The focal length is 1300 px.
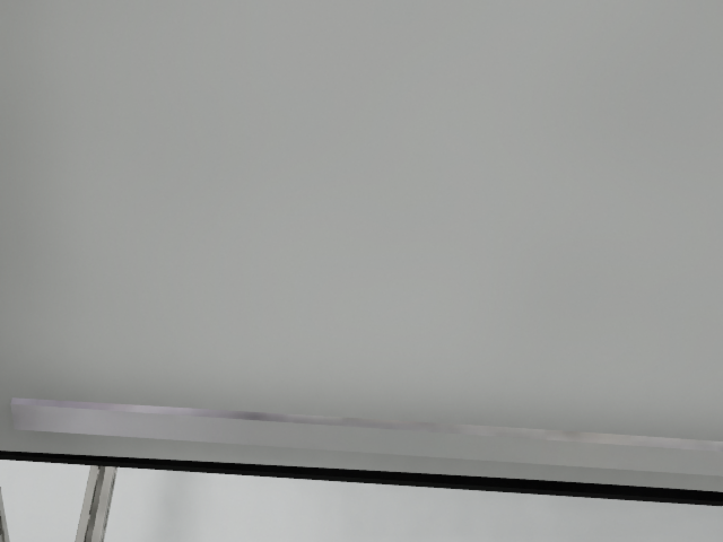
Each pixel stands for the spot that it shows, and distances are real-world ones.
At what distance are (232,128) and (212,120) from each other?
0.012 m

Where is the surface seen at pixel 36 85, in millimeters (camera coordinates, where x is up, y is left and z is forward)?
(108, 188, 754)

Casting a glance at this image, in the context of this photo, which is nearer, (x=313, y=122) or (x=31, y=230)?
(x=313, y=122)

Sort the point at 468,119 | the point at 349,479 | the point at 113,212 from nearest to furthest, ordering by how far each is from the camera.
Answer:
the point at 468,119 < the point at 113,212 < the point at 349,479

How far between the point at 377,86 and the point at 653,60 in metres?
0.156

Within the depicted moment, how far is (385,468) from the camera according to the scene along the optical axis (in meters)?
1.003

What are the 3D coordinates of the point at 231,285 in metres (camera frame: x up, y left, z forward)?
(-0.009, 0.087, 0.864)

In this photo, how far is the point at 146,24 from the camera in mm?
724

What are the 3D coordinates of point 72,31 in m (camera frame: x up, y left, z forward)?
(0.134, 0.161, 0.728)

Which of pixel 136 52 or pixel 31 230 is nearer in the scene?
pixel 136 52

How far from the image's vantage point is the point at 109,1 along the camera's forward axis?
2.343 ft

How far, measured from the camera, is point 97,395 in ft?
3.097

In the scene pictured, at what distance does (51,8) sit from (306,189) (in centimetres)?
18.8

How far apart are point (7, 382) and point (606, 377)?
1.404 feet

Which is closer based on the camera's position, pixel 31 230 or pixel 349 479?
pixel 31 230

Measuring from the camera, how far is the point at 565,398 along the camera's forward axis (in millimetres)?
942

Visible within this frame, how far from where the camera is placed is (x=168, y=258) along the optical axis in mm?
848

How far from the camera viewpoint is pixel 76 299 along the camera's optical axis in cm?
87.5

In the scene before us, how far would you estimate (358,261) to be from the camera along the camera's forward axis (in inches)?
33.36

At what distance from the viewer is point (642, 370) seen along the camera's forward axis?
919mm

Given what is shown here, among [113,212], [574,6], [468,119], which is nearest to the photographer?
[574,6]

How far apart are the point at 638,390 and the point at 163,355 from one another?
1.114 ft

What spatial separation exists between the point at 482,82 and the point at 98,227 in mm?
264
